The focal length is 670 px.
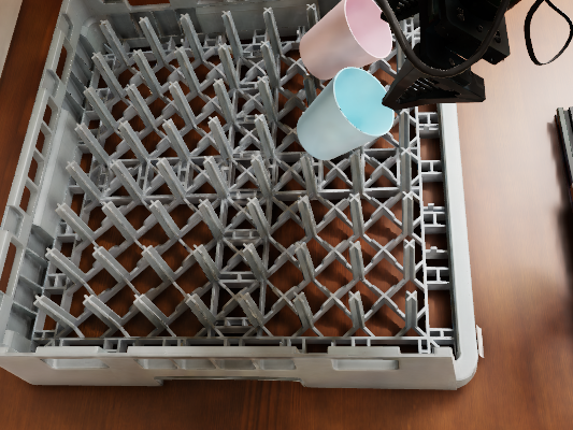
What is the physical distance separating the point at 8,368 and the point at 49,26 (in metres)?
0.543

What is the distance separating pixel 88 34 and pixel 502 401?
2.260ft

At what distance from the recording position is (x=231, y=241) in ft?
2.506

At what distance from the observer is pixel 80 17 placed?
893 millimetres

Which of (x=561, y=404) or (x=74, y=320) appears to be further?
(x=74, y=320)

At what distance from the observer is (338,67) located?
728 millimetres

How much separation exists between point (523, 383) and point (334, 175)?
30.3cm

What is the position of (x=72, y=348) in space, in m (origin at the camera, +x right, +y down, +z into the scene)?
(-0.204, 0.127, 0.637)

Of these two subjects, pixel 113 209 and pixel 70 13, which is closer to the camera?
pixel 113 209

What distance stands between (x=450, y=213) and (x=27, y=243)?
1.541 ft

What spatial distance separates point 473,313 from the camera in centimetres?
66.3

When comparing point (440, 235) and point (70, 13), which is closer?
point (440, 235)

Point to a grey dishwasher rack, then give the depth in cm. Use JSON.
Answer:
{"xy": [4, 325], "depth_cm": 70.3}

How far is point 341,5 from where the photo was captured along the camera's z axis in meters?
0.696

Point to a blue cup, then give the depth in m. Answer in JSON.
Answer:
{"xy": [363, 113], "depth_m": 0.707}

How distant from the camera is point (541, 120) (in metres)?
0.790

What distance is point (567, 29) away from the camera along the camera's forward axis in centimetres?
84.6

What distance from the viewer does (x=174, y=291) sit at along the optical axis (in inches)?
29.99

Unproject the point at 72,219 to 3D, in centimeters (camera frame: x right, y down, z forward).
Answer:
(-23.6, 0.5, 74.0)
